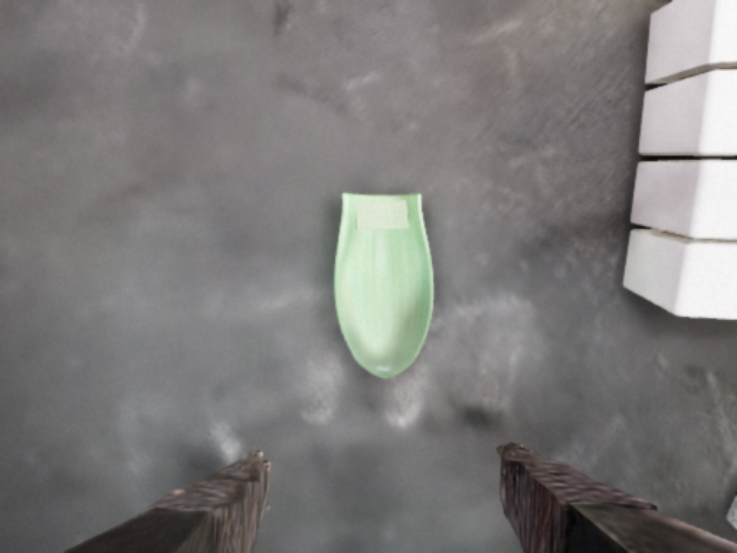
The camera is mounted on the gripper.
point (284,412) distance from viewpoint = 20 cm
Distance (the husk leaf at (385,329), point (441,136)) = 7 cm
the husk leaf at (385,329) observed depth = 18 cm
point (284,412)–point (513,242) distance = 11 cm
